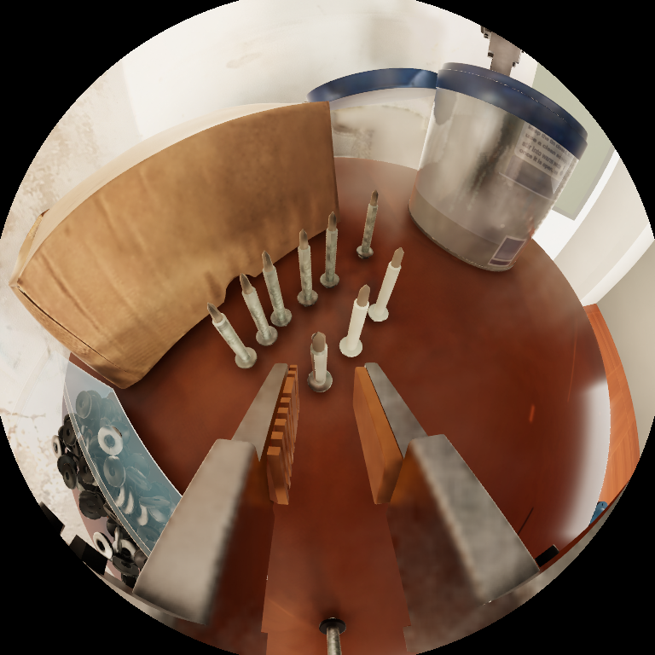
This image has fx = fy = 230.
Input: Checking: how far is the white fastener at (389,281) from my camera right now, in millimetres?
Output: 112 millimetres
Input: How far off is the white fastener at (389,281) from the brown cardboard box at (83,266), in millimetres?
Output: 153 millimetres
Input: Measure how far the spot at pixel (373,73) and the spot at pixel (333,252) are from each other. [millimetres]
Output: 152 millimetres
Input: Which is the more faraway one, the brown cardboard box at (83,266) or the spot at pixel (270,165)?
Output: The spot at pixel (270,165)
